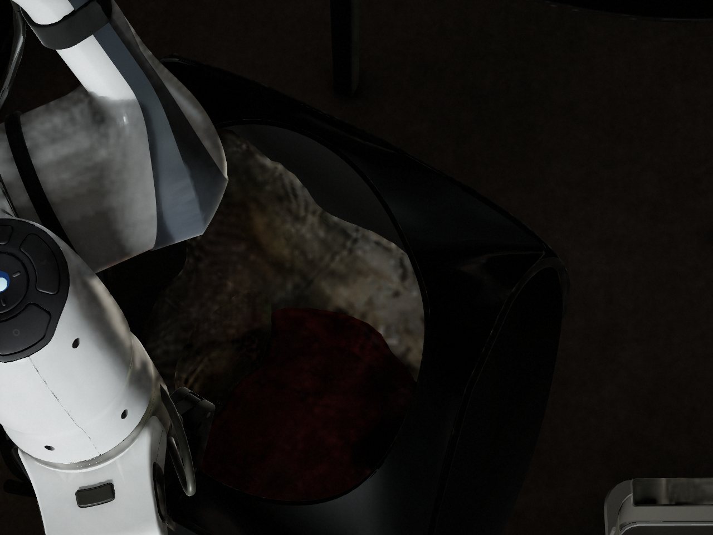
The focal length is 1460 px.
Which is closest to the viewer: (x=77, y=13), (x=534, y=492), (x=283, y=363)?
(x=77, y=13)

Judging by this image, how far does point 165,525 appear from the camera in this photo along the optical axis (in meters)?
0.812

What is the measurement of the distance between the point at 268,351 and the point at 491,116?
1.649 feet

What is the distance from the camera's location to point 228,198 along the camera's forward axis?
1.346 m

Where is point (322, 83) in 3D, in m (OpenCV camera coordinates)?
(-0.039, -0.211, 1.677)

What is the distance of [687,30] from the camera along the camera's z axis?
1.683 m

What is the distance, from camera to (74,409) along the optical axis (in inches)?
29.17

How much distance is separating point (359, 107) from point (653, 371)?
1.449 ft

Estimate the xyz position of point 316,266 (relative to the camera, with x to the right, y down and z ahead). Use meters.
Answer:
(-0.037, -0.001, 1.361)

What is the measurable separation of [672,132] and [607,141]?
0.073 meters

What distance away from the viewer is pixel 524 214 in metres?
1.631

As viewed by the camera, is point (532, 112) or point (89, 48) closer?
point (89, 48)

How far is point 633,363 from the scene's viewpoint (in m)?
1.585

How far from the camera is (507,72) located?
1675 millimetres

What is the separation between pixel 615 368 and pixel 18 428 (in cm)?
94.8

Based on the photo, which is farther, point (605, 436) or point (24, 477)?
point (605, 436)

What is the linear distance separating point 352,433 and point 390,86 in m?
0.546

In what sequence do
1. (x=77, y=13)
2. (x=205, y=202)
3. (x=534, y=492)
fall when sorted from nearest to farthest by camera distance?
1. (x=77, y=13)
2. (x=205, y=202)
3. (x=534, y=492)

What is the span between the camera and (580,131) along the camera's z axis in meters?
1.655

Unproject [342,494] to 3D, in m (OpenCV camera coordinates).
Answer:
(-0.010, 0.157, 1.012)

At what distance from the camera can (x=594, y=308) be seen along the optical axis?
1602mm

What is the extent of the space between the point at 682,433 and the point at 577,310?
0.566 ft
